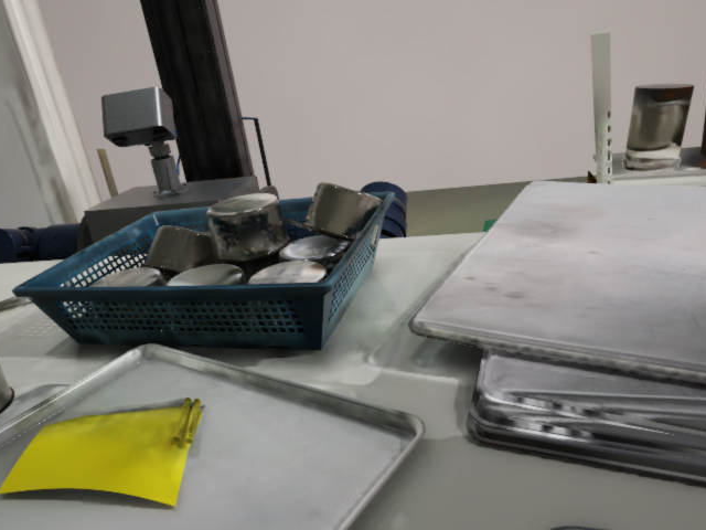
Checking the silver baking tray @ [635, 283] against the blue basket @ [52, 299], the one with less depth is the silver baking tray.
Checking the yellow cloth @ [153, 465] against the silver cup @ [263, 229], the one with less depth is the yellow cloth.
Checking point [368, 483] against point [308, 242], the one with less depth is point [368, 483].
